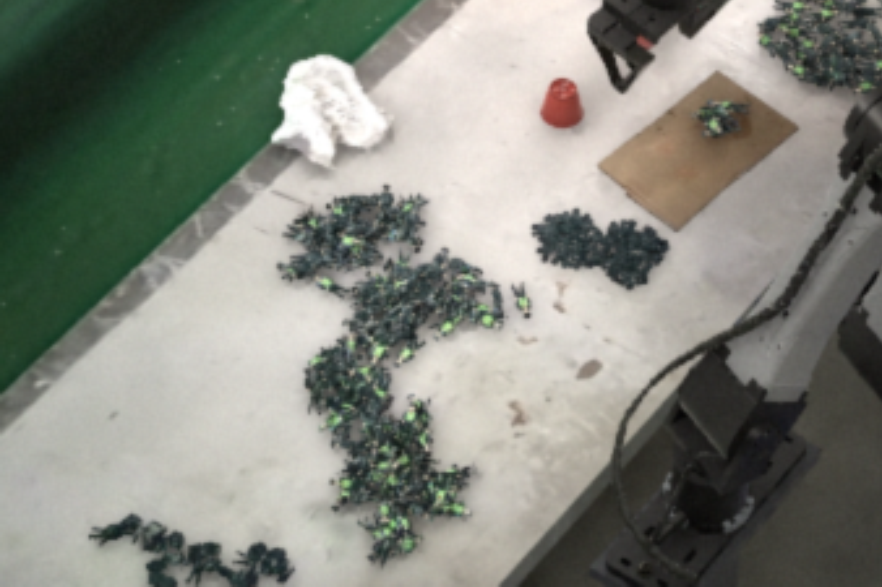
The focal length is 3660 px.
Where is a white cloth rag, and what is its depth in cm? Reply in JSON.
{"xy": [309, 126], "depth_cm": 318.0}
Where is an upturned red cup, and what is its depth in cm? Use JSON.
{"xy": [562, 113], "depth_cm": 321.7}
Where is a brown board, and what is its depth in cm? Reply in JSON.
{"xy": [671, 176], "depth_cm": 319.2}
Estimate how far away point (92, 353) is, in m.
3.036
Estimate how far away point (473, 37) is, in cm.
329.6
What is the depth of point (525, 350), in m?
3.059
